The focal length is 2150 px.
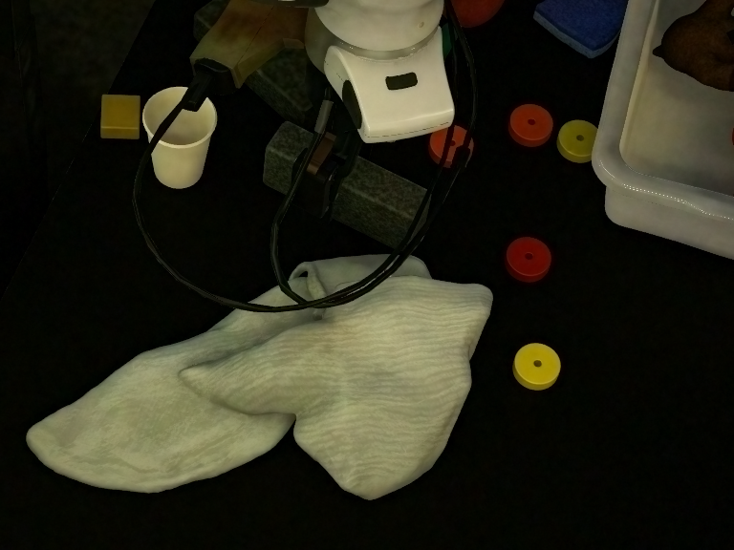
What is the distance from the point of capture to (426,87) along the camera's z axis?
1432 millimetres

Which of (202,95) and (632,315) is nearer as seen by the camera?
(202,95)

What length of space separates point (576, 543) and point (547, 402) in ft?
0.374

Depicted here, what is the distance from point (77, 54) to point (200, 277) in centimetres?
104.3

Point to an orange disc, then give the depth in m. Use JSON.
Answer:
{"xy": [539, 127], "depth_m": 1.711}

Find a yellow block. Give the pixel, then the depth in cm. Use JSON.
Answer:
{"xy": [118, 114], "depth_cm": 167.5}

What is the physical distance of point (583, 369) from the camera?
1.617m

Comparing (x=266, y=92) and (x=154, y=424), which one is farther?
(x=266, y=92)

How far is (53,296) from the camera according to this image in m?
1.608

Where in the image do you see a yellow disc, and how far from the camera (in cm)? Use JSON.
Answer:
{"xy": [538, 371], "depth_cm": 159.9}

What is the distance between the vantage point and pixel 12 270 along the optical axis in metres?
2.328

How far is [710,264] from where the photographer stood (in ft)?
5.493

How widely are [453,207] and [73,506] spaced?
0.383 meters

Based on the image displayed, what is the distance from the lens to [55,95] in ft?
8.454

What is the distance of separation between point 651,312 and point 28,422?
47.8cm

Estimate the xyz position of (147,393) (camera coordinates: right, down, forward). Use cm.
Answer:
(-15.7, 8.5, 154.4)

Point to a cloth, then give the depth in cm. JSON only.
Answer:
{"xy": [385, 376], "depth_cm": 153.2}

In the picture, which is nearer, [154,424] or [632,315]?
[154,424]

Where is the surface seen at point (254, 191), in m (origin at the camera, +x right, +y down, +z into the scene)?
(-0.087, -0.065, 1.670)

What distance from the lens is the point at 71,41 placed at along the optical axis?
8.591 ft

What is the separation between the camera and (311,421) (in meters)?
1.527
